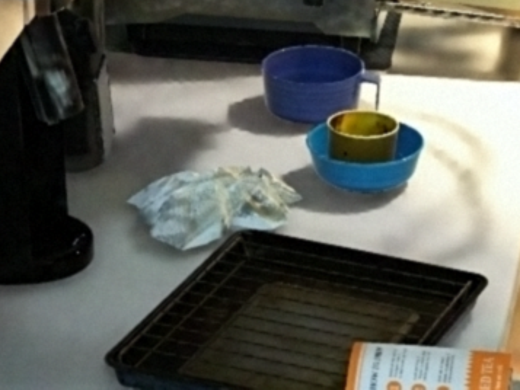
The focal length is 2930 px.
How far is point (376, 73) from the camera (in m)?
3.19
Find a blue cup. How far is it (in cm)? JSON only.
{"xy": [305, 82], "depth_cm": 313.1}
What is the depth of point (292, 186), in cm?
291.1
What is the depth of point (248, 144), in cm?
300.2
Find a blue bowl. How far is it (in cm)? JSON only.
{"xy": [338, 178], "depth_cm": 288.1}
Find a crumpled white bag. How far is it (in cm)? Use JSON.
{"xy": [239, 200], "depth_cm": 280.4}
